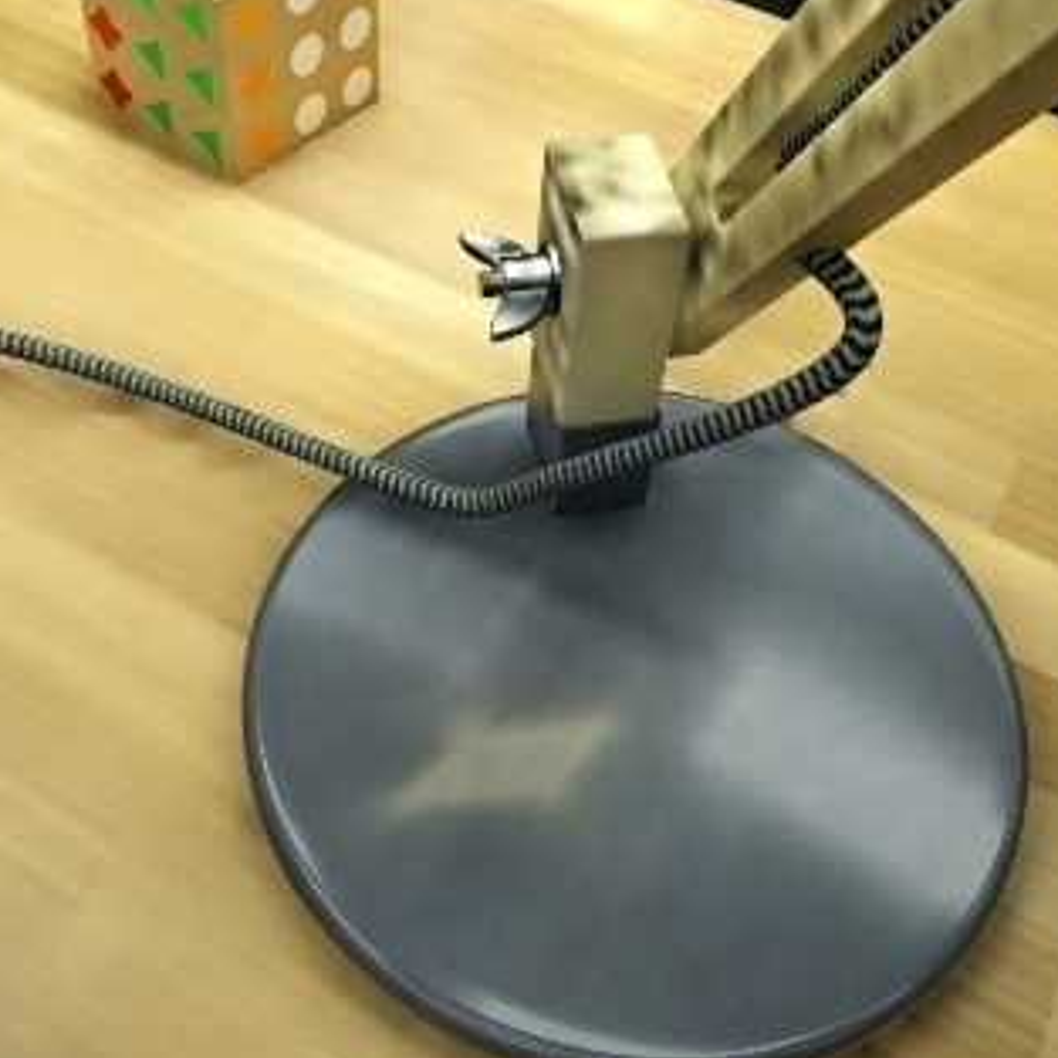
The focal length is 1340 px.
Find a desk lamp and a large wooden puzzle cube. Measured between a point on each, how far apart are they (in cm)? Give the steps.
Desk lamp: at (796, 853), depth: about 23.2 cm
Large wooden puzzle cube: at (265, 8), depth: about 33.3 cm
Gap across the image: about 20.9 cm
Depth gap = 33.3 - 23.2 = 10.1 cm
Distance = sqrt(gap across the image^2 + depth gap^2) = sqrt(20.9^2 + 10.1^2) = 23.2 cm
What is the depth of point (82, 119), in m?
0.374
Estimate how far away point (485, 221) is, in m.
0.358
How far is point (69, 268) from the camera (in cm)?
33.2
